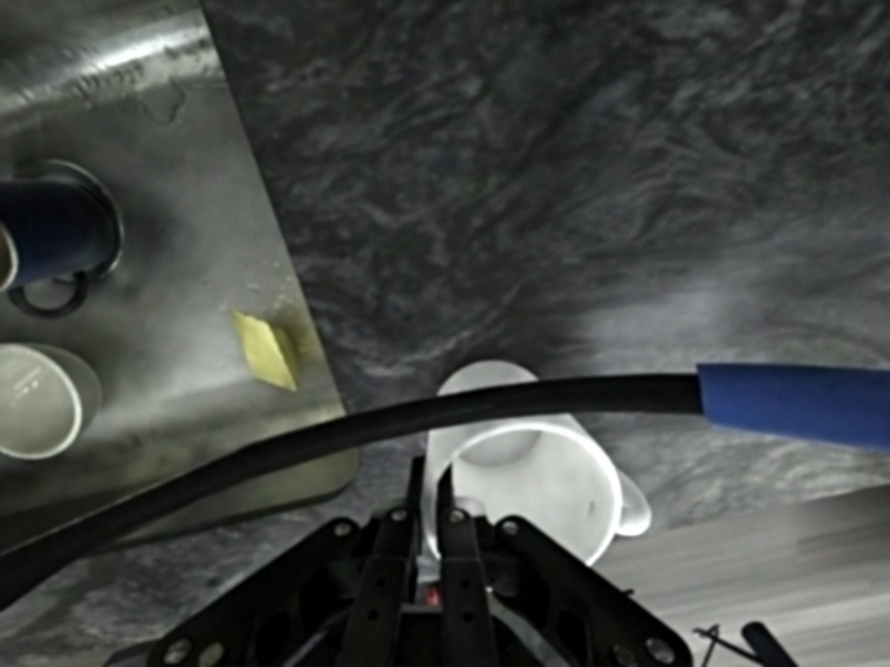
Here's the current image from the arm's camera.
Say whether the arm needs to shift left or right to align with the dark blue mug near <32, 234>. left
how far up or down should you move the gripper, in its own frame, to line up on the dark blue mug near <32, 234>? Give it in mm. 111 mm up
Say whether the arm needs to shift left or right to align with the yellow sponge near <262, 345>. left
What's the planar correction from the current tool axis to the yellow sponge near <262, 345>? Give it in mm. 163 mm to the left, then 12 mm up
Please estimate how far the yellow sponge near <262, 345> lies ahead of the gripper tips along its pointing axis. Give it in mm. about 181 mm
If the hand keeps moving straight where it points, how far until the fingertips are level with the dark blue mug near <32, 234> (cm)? about 15.7 cm
